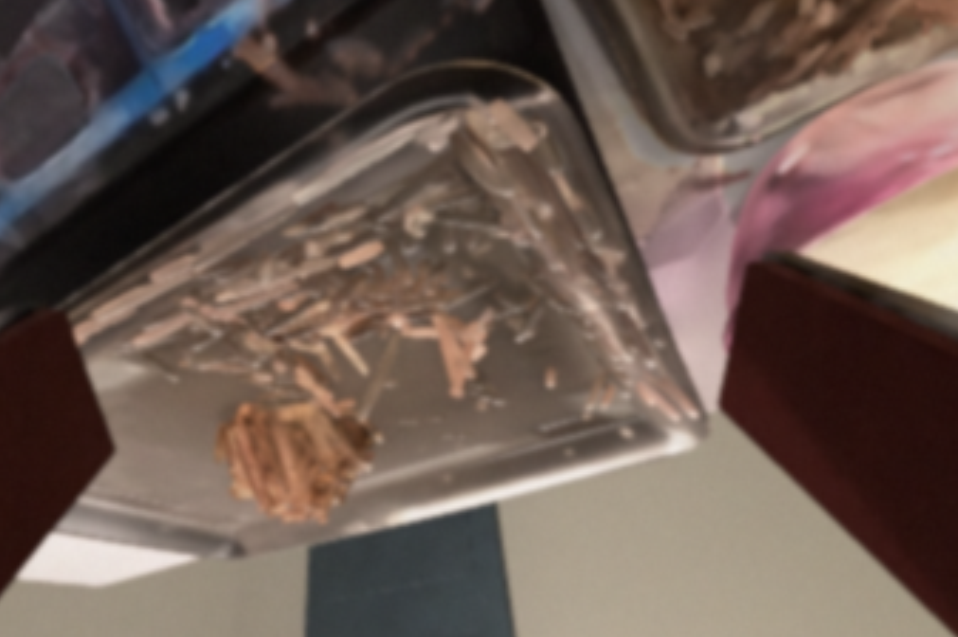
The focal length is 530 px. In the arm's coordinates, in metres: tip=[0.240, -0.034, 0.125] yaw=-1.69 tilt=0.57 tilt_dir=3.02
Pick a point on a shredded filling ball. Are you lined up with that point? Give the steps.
Shredded filling ball: at (305, 464)
Where the gripper would land: (399, 138)
Offset right in the image ≈ -0.047 m
Offset up in the image ≈ -0.138 m
Image right, in the arm's axes = (cos(yaw), sin(yaw)) = (cos(-1.69), sin(-1.69)) = (-0.119, -0.993)
Image up, in the arm's axes = (-sin(yaw), cos(yaw)) = (0.993, -0.119)
Move = offset right × image right + offset up × image up = -0.047 × (-0.119, -0.993) + (-0.138) × (0.993, -0.119) = (-0.131, 0.063) m
Target = tip + move = (0.240, -0.034) + (-0.131, 0.063) = (0.109, 0.029) m
Length of the move = √((-0.131)² + 0.063²) = 0.145 m
Lined up (within 0.02 m)? 0.145 ≥ 0.02, so no
